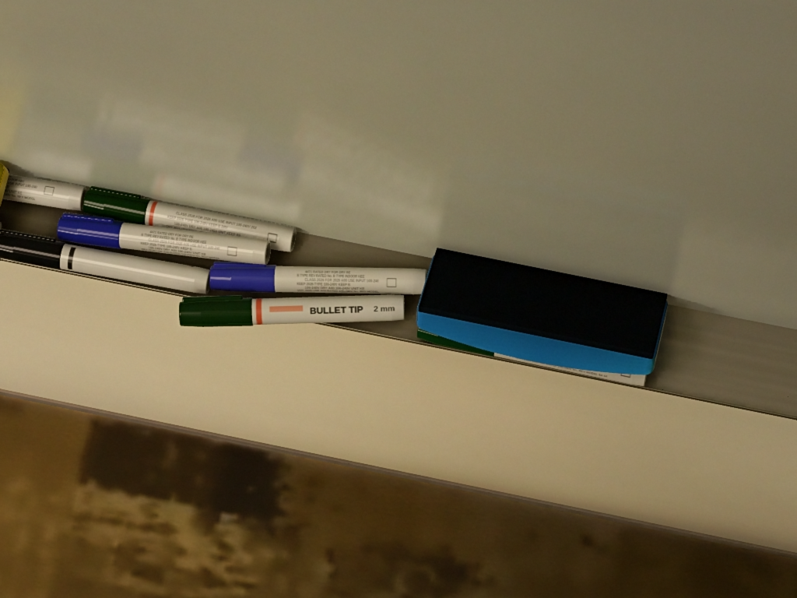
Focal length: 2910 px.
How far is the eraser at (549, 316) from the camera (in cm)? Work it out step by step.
Real size ≈ 15.0 cm
Endpoints: (421, 291), (660, 339)
Apparent size = √((660 - 421)² + (339 - 291)²) = 244 px
Distance = focal length · real size / apparent size = 2910 · 15.0 / 244 = 178.9 cm
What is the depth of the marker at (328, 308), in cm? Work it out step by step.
Real size ≈ 9.6 cm
Endpoints: (252, 311), (404, 307)
Apparent size = √((404 - 252)² + (311 - 307)²) = 152 px
Distance = focal length · real size / apparent size = 2910 · 9.6 / 152 = 183.8 cm
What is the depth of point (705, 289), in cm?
177.5
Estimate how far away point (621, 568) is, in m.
2.608
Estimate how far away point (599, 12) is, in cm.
135.3
